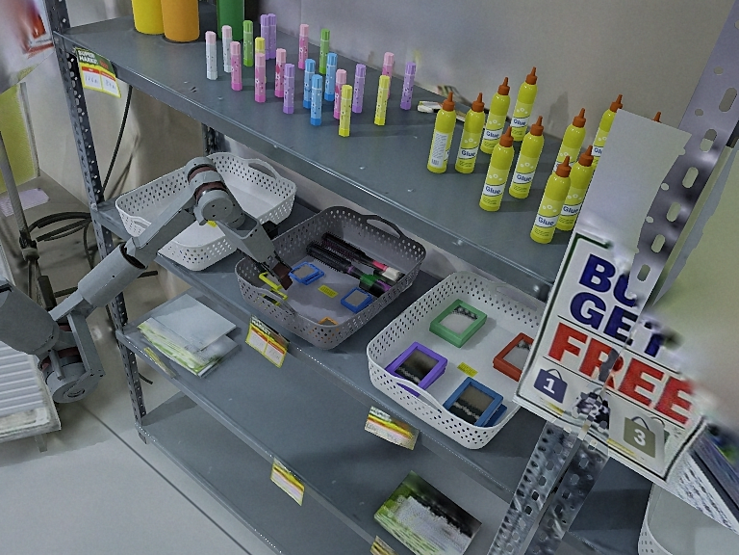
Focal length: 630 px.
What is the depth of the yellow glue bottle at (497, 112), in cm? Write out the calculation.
Actual size ≈ 11.6 cm
Endpoints: (487, 153), (506, 77)
Apparent size = √((506 - 487)² + (153 - 77)²) = 78 px
Distance from the camera = focal length × actual size / apparent size = 630 × 11.6 / 78 = 93.7 cm
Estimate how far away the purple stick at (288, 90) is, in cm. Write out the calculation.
Actual size ≈ 7.8 cm
Endpoints: (288, 113), (289, 63)
Apparent size = √((289 - 288)² + (113 - 63)²) = 50 px
Distance from the camera = focal length × actual size / apparent size = 630 × 7.8 / 50 = 98.3 cm
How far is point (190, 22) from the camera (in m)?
1.19
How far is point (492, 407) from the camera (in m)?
1.04
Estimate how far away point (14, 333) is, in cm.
83.1
